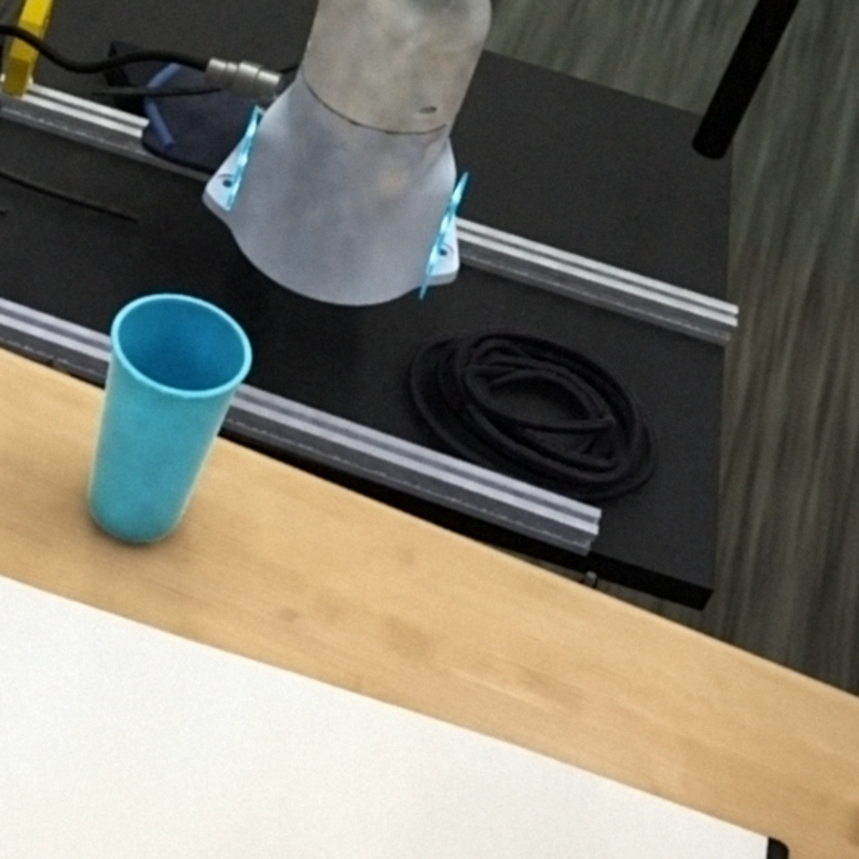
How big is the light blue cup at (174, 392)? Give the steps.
Actual size ≈ 14.2 cm
Edge pixels: (153, 539), (188, 296)
Size in pixels = √((188 - 153)² + (539 - 296)²) = 246 px
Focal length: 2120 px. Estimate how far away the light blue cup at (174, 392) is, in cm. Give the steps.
Distance = focal length · actual size / size in pixels = 2120 · 14.2 / 246 = 122.4 cm
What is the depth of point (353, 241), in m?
1.430
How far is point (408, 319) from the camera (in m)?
1.643
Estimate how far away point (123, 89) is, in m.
1.588
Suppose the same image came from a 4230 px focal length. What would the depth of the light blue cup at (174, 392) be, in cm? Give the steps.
Distance = focal length · actual size / size in pixels = 4230 · 14.2 / 246 = 244.2 cm
